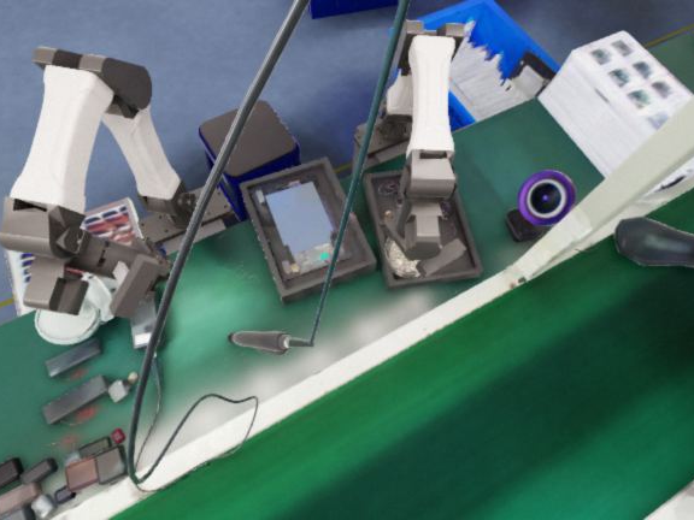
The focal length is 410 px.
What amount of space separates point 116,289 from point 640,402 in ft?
3.692

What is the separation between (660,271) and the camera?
38.52 inches

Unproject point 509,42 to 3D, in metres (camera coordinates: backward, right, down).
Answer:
(-1.402, 0.556, -0.744)

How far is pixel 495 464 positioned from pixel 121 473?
69.2 centimetres

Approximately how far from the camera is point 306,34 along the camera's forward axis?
2303 mm

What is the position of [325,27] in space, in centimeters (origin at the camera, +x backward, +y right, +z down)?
(-233.3, -11.6, -130.9)

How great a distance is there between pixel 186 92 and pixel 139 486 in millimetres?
1884

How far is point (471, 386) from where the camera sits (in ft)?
2.800

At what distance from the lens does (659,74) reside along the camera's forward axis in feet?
3.471

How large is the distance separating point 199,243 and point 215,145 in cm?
58.7

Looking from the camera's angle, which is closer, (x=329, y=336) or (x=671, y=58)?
(x=329, y=336)

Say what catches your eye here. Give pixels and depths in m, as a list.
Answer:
- purple ring lamp (534,198): 0.904 m
- tablet (303,243): 0.911 m
- dark grey tray (339,205): 0.959 m

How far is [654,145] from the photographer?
0.526 meters

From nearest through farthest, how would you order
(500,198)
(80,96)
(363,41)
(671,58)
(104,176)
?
(80,96) < (500,198) < (671,58) < (104,176) < (363,41)

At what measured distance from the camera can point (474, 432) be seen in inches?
32.22

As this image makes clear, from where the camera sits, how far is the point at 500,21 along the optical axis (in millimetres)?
1394

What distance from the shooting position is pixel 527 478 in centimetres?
78.9

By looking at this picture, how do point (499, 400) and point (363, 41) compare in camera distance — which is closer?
point (499, 400)
